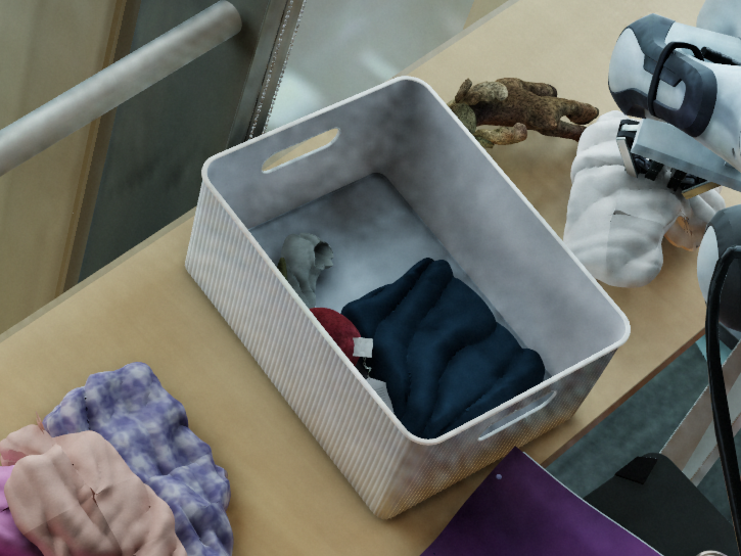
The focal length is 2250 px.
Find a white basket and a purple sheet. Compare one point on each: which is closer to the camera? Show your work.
White basket: at (382, 175), depth ≈ 248.1 cm
Purple sheet: at (540, 538), depth ≈ 220.1 cm
Depths: 220.1 < 248.1
Closer to the camera: purple sheet
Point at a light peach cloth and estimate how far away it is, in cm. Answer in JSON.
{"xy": [99, 502], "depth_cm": 208.1}
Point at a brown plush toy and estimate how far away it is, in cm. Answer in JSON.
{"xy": [545, 110], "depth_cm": 248.9}
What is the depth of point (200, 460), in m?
2.195
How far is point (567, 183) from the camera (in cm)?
254.7
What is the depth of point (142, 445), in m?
2.181
